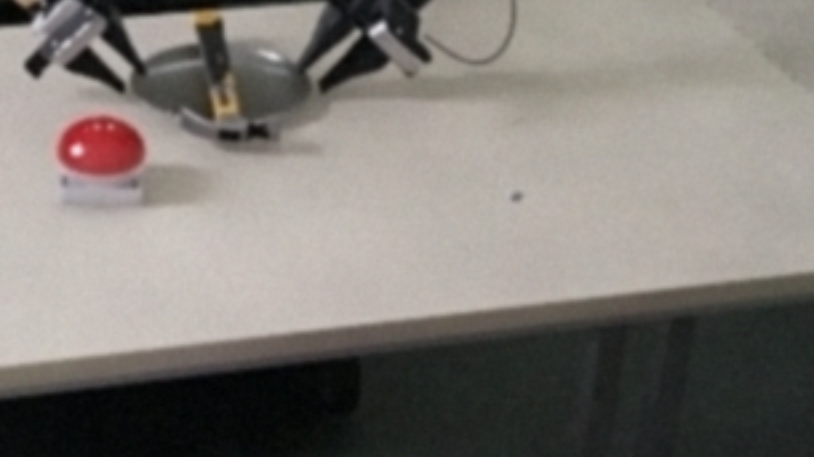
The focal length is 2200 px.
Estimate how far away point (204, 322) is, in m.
2.02
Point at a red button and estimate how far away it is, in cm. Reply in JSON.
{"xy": [108, 145], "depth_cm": 217.5}
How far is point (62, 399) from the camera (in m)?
2.95
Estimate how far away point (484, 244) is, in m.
2.16
